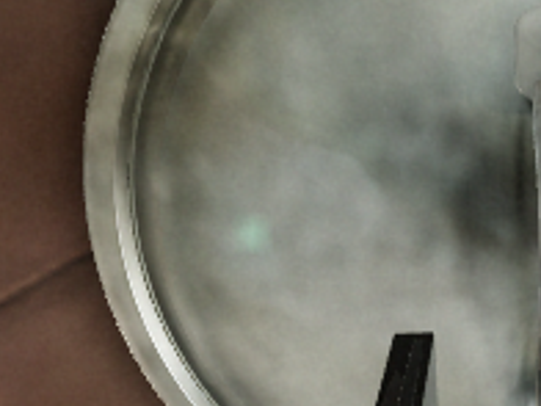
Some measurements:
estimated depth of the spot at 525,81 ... 11.5 cm
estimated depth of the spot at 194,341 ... 17.1 cm
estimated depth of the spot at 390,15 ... 12.3 cm
